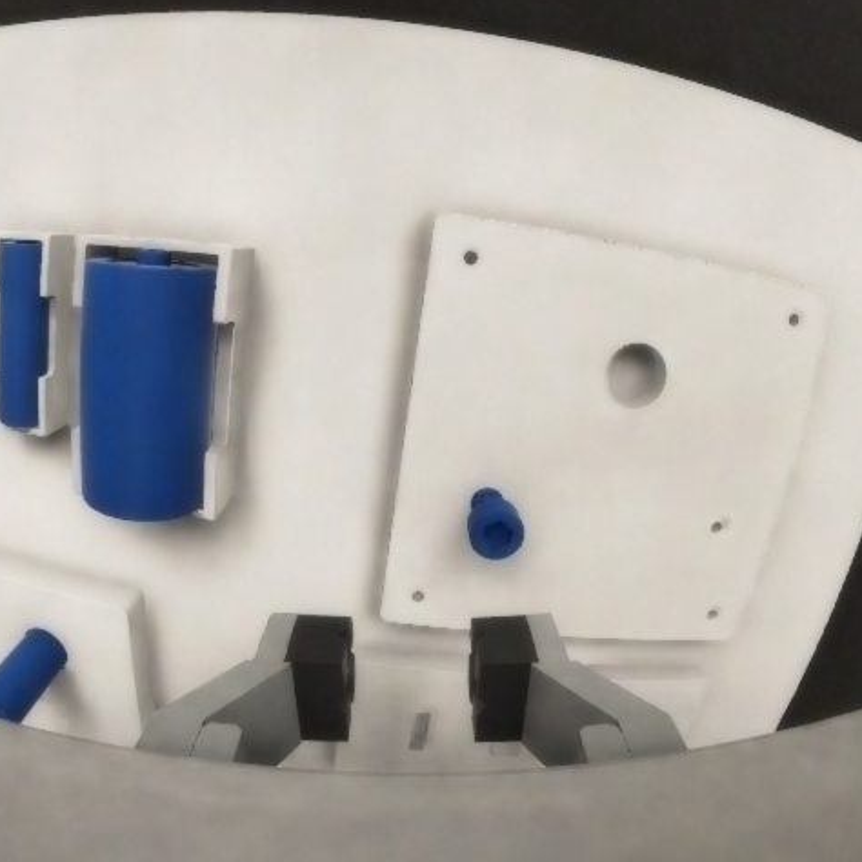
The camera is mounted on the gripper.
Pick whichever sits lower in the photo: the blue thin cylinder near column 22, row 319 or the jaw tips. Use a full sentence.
The jaw tips are lower in the photo.
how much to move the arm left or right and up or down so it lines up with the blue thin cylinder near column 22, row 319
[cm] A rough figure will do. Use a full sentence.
In the plane normal to the approach direction, the tool must move to align with the blue thin cylinder near column 22, row 319 by 10 centimetres to the left and 6 centimetres up.
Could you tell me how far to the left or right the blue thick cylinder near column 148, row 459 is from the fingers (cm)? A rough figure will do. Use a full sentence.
For the fingers to line up with the blue thick cylinder near column 148, row 459, the hand should shift 6 centimetres to the left.
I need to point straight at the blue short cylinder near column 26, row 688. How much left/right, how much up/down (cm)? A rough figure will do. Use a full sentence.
To center the blue short cylinder near column 26, row 688 on the tool axis, the gripper moves 11 centimetres to the left and 4 centimetres down.
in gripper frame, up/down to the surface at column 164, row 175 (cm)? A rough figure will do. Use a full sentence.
The up/down offset of the surface at column 164, row 175 from the tool axis, in the gripper frame, is 9 centimetres up.
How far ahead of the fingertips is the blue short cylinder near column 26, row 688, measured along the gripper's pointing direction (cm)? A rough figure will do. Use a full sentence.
For the fingertips to be even with the blue short cylinder near column 26, row 688, the arm must advance 2 centimetres.
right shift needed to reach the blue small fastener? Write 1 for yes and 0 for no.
1
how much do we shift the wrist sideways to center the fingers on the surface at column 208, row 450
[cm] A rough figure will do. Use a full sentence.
Centering the tool tip on the surface at column 208, row 450 calls for a sideways translation of 5 centimetres to the left.
